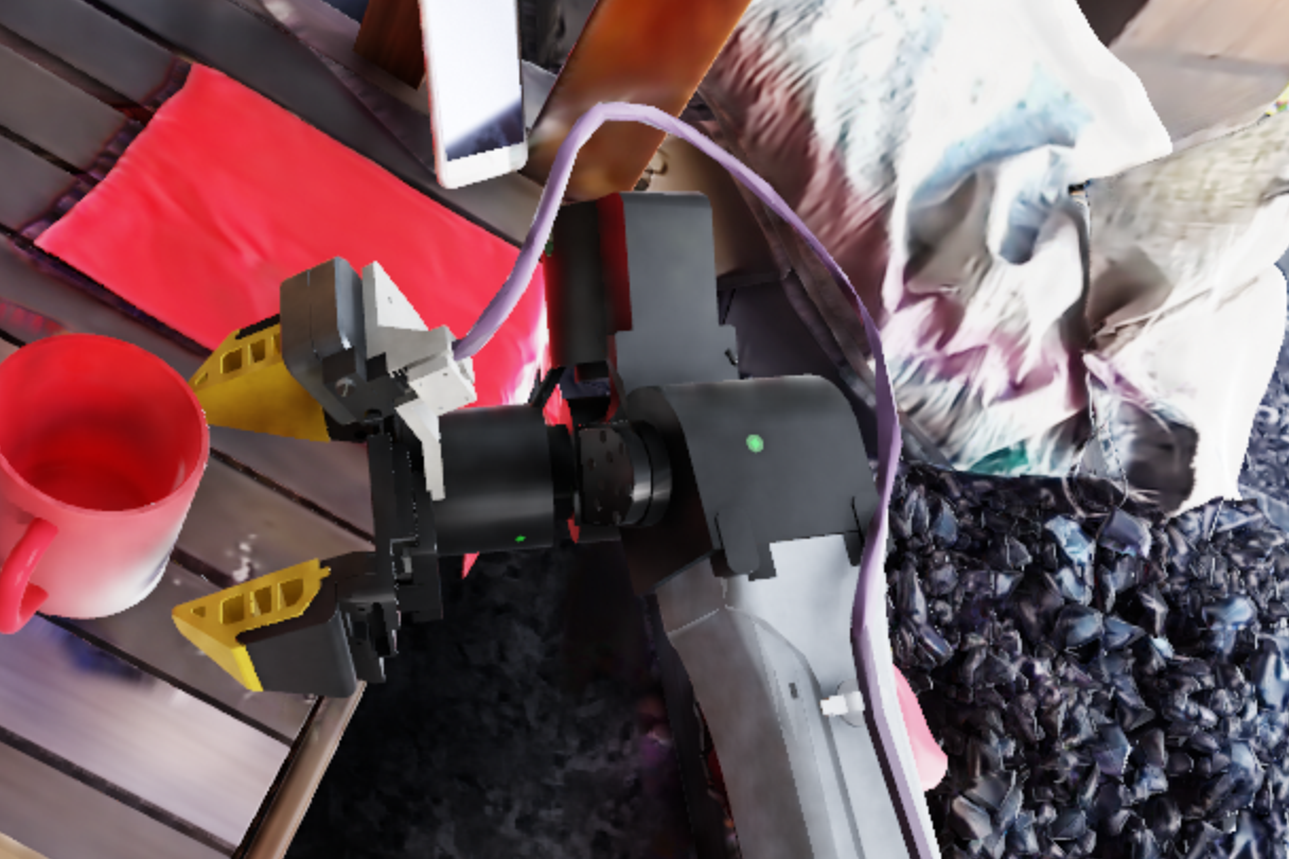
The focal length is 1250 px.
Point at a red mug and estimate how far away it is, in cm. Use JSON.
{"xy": [96, 476], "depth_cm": 53.7}
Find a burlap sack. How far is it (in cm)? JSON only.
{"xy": [1243, 202], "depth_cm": 93.9}
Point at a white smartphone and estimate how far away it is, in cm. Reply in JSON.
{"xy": [490, 60], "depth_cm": 67.1}
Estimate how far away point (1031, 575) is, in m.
1.016
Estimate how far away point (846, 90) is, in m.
1.086
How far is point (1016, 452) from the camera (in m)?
1.082
